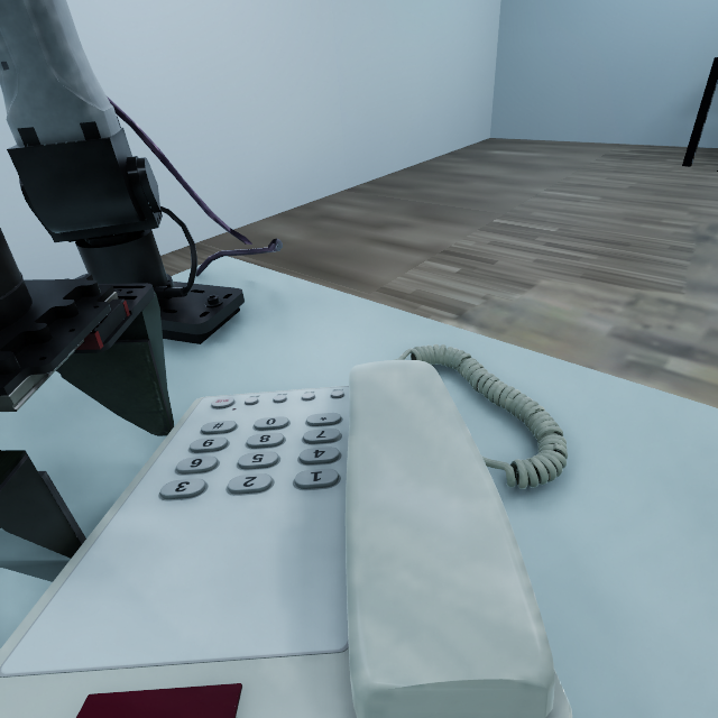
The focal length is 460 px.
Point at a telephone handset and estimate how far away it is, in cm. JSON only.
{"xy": [475, 628], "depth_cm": 10.5}
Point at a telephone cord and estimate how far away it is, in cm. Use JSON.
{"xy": [537, 422], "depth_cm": 26.7}
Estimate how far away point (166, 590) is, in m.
0.147
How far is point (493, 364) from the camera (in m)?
0.342
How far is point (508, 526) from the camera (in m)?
0.127
